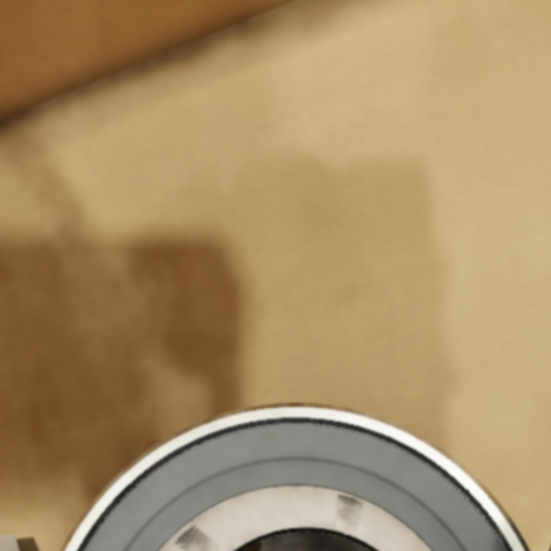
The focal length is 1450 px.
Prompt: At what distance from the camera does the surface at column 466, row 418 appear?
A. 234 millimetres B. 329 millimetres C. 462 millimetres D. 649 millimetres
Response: A

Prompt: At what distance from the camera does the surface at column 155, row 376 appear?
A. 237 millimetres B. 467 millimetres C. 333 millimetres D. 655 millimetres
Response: A

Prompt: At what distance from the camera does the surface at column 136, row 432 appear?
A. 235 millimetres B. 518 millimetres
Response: A

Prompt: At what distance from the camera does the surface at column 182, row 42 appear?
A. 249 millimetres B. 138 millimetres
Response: A

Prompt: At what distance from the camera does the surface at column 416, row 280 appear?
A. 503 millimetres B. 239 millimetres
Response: B

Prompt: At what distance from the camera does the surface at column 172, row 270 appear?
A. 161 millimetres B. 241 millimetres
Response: B

